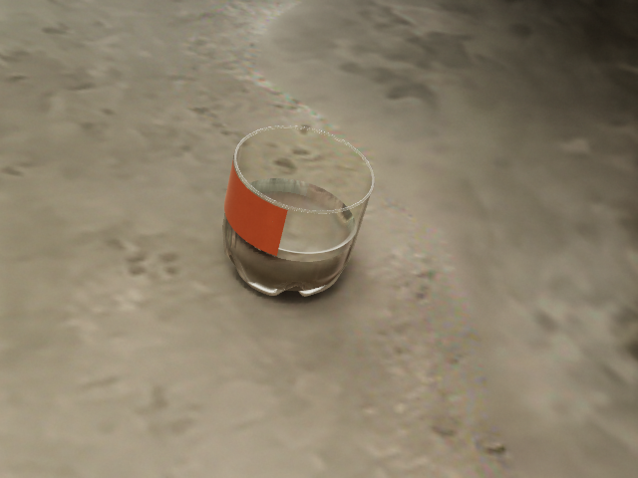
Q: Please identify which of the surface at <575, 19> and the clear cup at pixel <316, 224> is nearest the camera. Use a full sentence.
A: Of the surface at <575, 19> and the clear cup at pixel <316, 224>, the shallower in depth is the clear cup at pixel <316, 224>.
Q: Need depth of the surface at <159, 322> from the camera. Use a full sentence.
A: The depth of the surface at <159, 322> is 53.7 centimetres.
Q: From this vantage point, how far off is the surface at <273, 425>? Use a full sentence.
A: The camera is separated from the surface at <273, 425> by 50.6 centimetres.
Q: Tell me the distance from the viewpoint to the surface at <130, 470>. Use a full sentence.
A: Measured from the camera, the surface at <130, 470> is 47.5 centimetres away.
